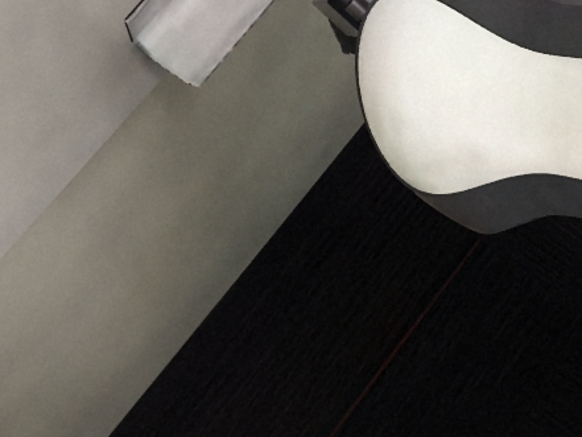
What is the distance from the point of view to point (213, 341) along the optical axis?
159.9cm

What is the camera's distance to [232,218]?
1.38m

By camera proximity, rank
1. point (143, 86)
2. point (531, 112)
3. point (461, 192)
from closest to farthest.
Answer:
point (531, 112)
point (461, 192)
point (143, 86)

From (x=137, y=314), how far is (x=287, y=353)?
358 millimetres

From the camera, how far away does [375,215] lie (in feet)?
5.46

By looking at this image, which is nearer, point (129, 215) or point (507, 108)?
point (507, 108)

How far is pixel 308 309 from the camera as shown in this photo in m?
1.61

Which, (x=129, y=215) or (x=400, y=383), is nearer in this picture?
(x=129, y=215)

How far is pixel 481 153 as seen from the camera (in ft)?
1.09

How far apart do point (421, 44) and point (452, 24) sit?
0.01 metres

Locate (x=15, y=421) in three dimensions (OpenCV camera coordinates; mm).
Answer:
(-272, 200, 1143)

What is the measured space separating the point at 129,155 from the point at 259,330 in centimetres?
68.7

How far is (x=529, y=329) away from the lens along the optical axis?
160.7 centimetres

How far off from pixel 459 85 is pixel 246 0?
0.46 m

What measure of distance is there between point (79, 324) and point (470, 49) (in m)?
0.85

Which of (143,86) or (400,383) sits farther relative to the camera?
(400,383)

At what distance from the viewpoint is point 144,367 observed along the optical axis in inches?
58.21

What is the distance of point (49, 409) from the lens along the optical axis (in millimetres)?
1221

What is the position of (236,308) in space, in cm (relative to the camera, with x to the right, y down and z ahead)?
(-7.6, 12.5, 161.6)

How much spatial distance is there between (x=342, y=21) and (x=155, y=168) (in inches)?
19.14

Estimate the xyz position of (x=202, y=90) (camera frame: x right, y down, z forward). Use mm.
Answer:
(-77, -112, 1009)

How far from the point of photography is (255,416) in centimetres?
156.4

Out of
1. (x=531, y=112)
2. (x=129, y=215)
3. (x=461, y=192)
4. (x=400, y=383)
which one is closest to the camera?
(x=531, y=112)
